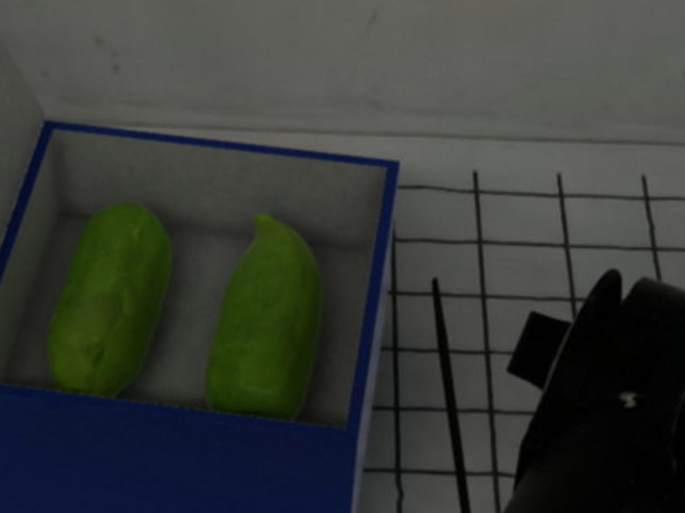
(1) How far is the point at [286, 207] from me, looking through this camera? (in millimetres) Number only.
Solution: 944
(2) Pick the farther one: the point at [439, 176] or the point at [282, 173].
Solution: point at [439, 176]
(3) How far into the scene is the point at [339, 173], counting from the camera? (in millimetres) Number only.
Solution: 923
